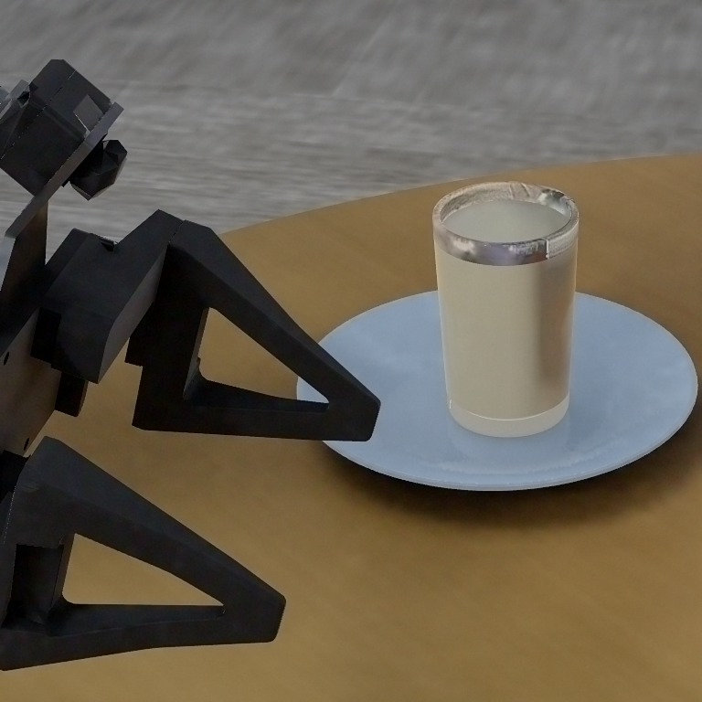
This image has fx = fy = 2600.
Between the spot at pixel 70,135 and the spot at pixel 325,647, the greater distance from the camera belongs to the spot at pixel 325,647.
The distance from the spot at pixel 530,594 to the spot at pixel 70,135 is 31 cm.
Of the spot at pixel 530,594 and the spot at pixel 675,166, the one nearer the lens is the spot at pixel 530,594.
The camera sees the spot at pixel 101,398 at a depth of 105 cm.
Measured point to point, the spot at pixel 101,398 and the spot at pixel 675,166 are 32 cm apart.
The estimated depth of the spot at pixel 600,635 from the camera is 90 cm.
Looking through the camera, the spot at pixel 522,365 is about 99 cm away.
